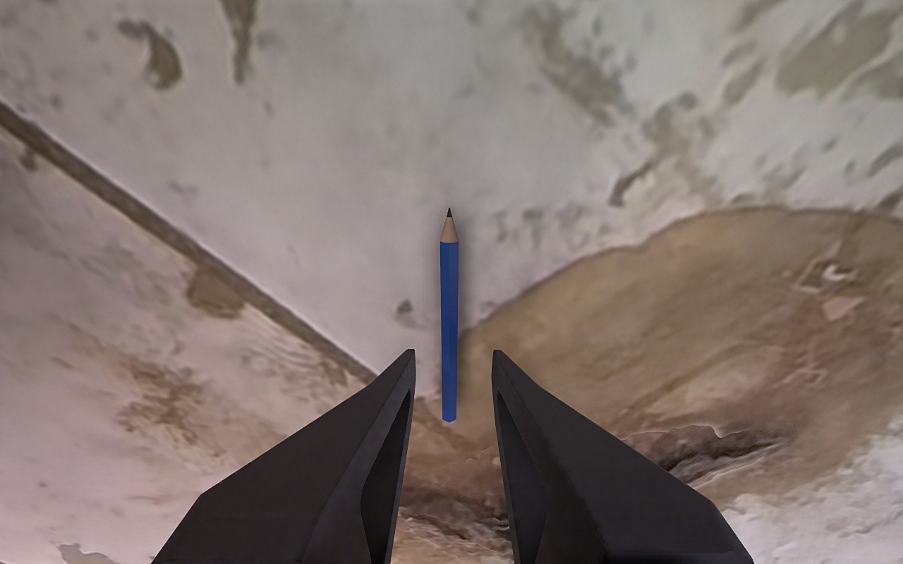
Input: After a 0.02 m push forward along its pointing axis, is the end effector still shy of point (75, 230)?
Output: No
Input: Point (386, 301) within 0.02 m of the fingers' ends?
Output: No
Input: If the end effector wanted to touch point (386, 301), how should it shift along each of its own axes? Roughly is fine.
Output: Left: 0.03 m, then up: 0.02 m, then forward: 0.01 m
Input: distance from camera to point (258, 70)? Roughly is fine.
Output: 0.09 m
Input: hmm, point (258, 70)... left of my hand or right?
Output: Left
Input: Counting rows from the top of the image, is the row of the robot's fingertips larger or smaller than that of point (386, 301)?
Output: Larger
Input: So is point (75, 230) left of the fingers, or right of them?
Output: Left
